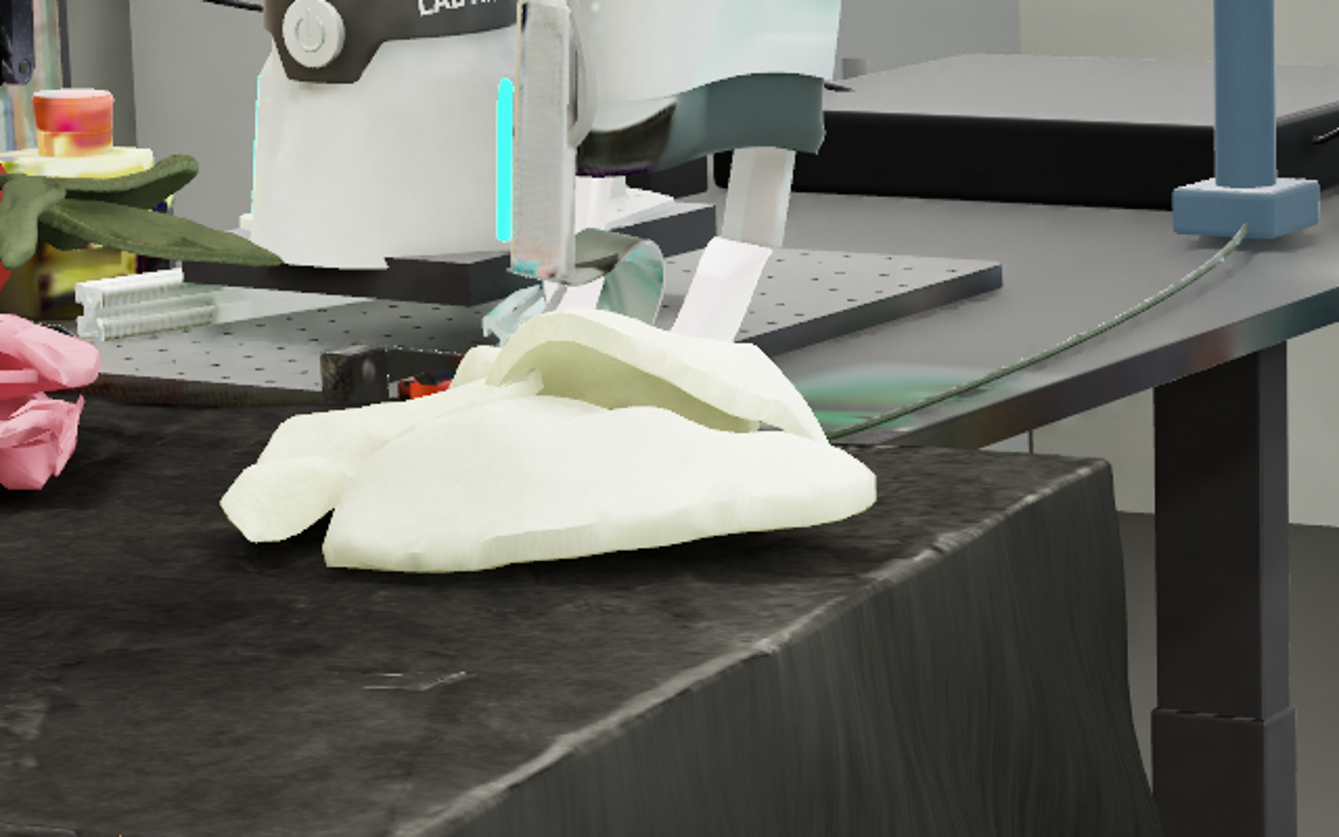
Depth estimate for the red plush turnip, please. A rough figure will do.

1.6 m

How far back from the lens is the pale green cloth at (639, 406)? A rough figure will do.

1.8 m

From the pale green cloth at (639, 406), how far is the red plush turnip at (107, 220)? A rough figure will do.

0.3 m

